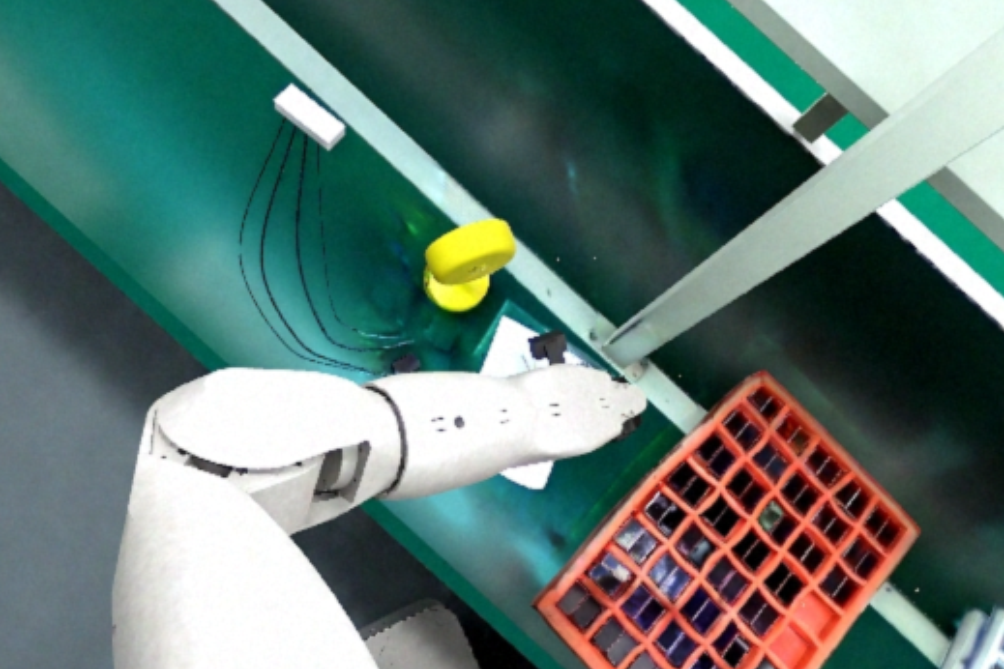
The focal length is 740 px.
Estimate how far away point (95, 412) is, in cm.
166.0
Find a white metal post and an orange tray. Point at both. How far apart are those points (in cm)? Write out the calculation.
White metal post: at (958, 115), depth ≈ 48.9 cm
Orange tray: at (803, 631), depth ≈ 103.5 cm
Gap across the image ≈ 55.8 cm
Depth gap = 103.5 - 48.9 = 54.6 cm
Distance = sqrt(gap across the image^2 + depth gap^2) = sqrt(55.8^2 + 54.6^2) = 78.1 cm
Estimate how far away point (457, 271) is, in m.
0.944
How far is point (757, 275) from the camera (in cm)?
74.2
